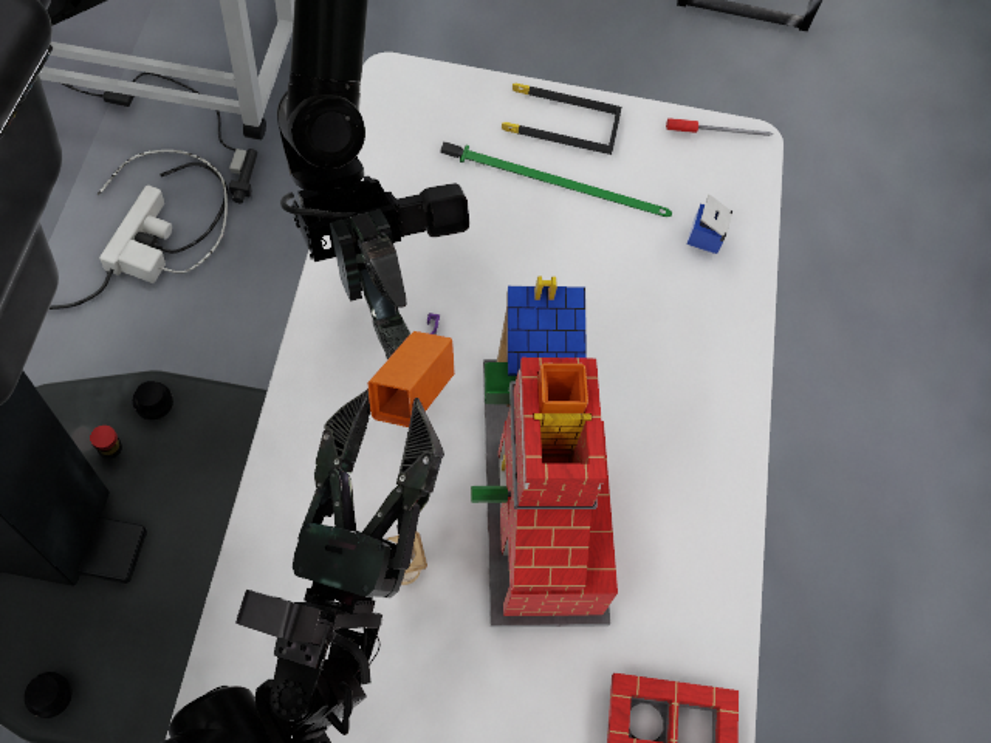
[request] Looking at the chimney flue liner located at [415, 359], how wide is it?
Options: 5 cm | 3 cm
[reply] 5 cm
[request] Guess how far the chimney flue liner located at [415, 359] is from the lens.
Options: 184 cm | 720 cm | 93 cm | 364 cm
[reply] 93 cm
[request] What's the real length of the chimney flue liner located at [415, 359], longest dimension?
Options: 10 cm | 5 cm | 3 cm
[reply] 10 cm
